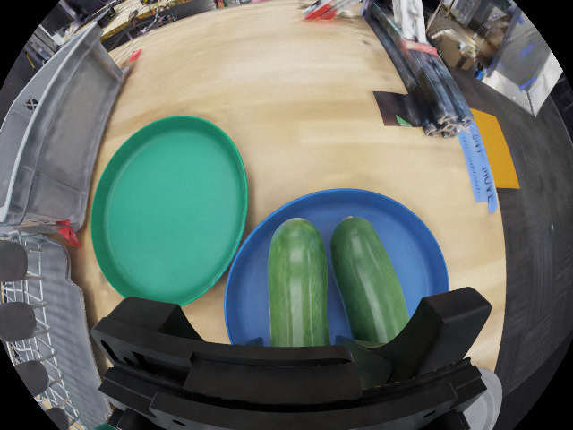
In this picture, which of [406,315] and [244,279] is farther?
[244,279]

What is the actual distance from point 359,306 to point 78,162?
34.5cm

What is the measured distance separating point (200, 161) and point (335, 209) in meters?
0.13

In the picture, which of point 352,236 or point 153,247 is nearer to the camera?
point 352,236

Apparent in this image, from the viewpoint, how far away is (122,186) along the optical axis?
0.19 metres

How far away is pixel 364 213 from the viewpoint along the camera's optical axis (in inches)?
6.82

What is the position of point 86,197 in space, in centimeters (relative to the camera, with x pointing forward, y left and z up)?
(18.9, 25.4, 2.2)

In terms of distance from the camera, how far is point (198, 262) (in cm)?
17.2

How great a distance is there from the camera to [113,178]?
188 mm

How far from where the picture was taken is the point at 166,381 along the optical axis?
0.03 m

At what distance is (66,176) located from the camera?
160 mm

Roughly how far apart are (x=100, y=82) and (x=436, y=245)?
1.501 ft

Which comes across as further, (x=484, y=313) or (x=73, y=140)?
(x=73, y=140)

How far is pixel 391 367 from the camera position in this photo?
5.2cm

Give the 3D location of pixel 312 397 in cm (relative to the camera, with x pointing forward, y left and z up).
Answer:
(2.4, -0.4, -2.8)

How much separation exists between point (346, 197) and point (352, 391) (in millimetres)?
152

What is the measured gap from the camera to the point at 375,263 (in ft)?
0.42
